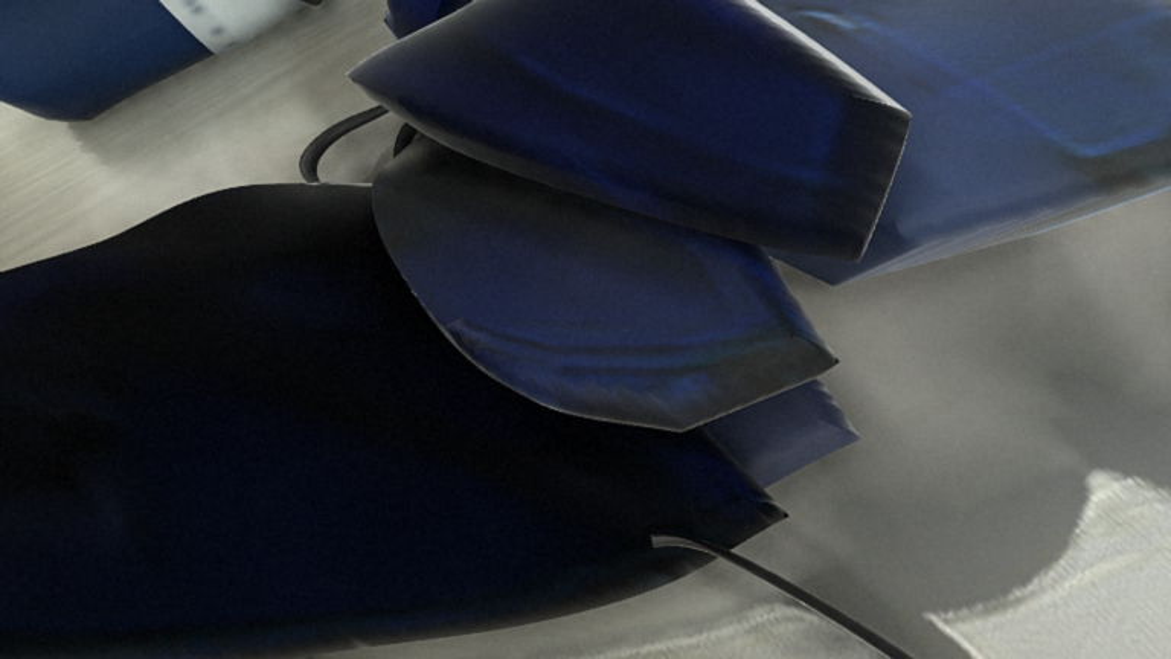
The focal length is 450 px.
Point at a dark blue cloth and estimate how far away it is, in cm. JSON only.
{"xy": [665, 84], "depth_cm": 7.7}
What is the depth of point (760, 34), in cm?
7.5
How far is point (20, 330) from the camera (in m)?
0.09
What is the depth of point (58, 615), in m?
0.08
